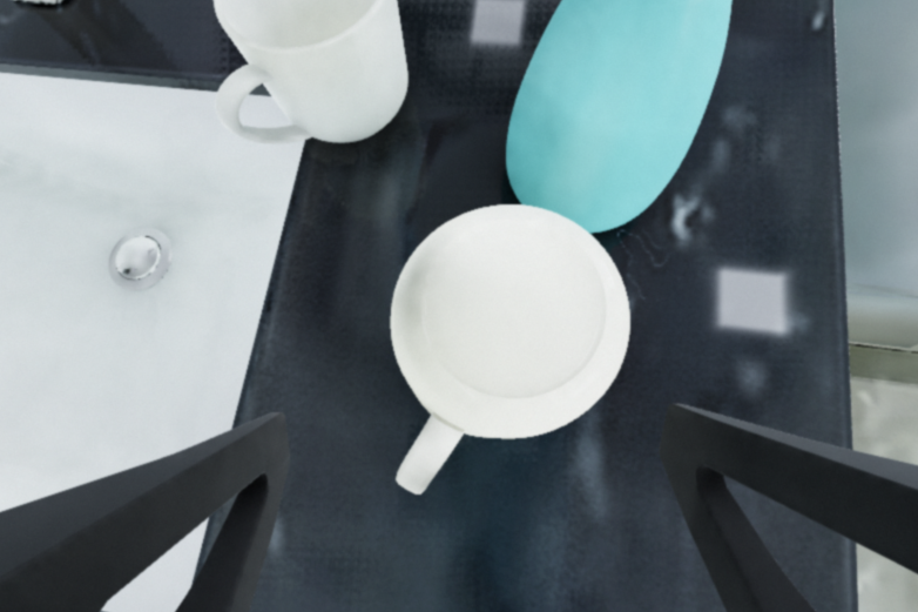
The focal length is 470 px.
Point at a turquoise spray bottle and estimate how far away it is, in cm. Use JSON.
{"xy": [608, 154], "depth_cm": 17.9}
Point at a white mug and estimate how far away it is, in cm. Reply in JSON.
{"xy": [518, 323], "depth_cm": 14.2}
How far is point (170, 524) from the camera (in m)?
0.064
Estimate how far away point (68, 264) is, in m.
0.447
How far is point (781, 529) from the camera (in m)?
0.206
